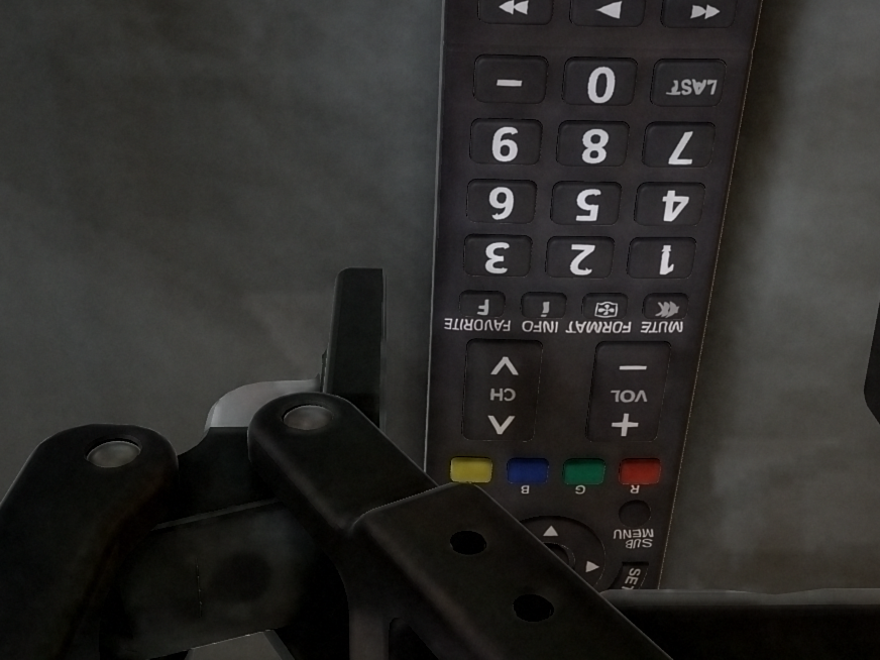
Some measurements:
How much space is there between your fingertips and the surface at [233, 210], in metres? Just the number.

0.08

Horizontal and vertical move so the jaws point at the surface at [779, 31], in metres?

right 0.03 and up 0.03

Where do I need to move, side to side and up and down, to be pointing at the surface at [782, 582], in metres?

right 0.06 and down 0.10

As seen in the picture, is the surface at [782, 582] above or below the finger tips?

below

